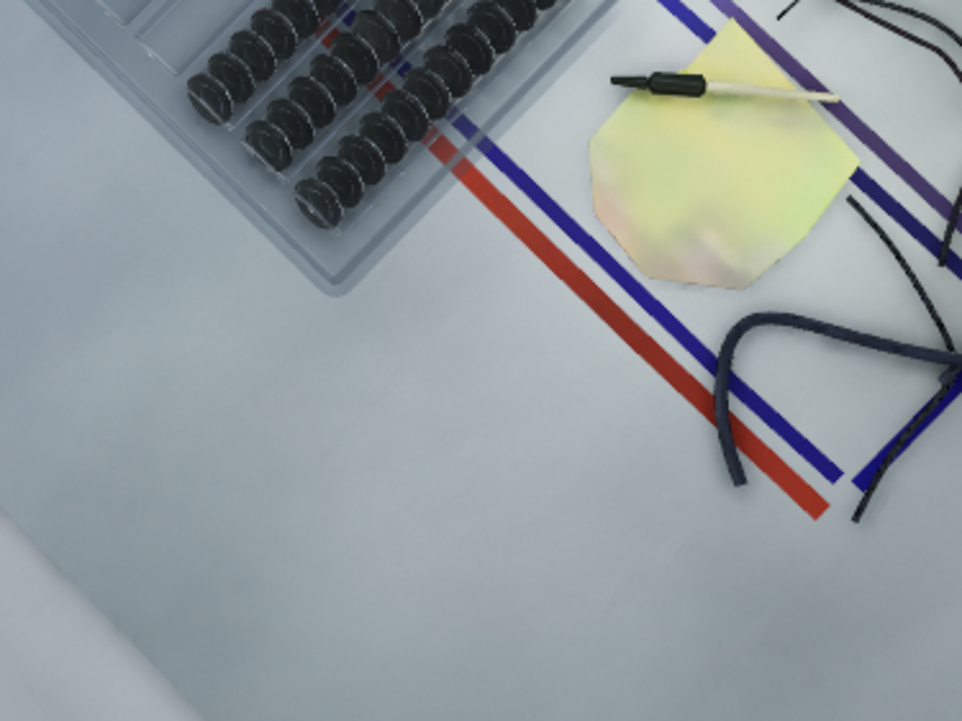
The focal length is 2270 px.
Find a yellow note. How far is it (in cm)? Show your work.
Location: (732, 173)
Opposite edges: (593, 181), (833, 199)
Apparent span = sqrt((833 - 593)^2 + (199 - 181)^2) = 241 px
True span: about 13.0 cm
Distance from the camera = focal length * true span / apparent span = 2270 * 13.0 / 241 = 122.4 cm
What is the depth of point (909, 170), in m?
1.240
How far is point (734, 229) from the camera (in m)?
1.244
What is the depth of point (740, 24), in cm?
126.4
